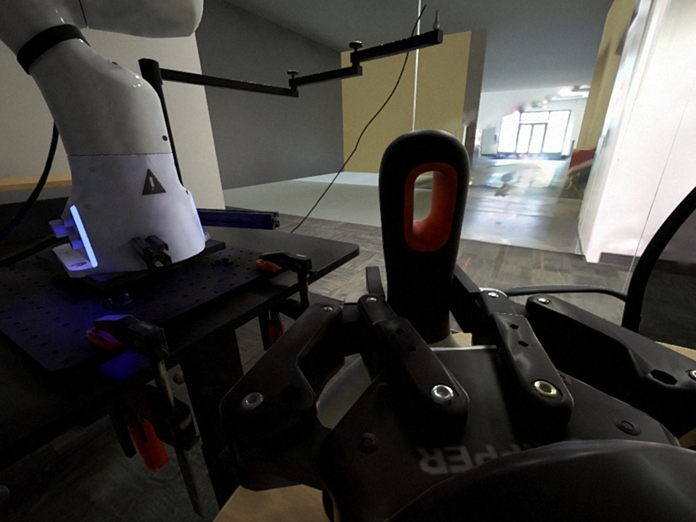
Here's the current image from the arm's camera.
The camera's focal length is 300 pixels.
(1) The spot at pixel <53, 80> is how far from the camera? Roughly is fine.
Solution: ~33cm.
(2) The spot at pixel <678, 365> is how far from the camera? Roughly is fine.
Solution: ~8cm.
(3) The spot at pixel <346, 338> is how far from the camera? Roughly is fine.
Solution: ~12cm.
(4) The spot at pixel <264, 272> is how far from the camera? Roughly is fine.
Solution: ~46cm.
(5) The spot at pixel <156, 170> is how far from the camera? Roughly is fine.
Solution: ~40cm.
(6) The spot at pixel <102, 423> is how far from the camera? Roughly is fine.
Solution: ~107cm.
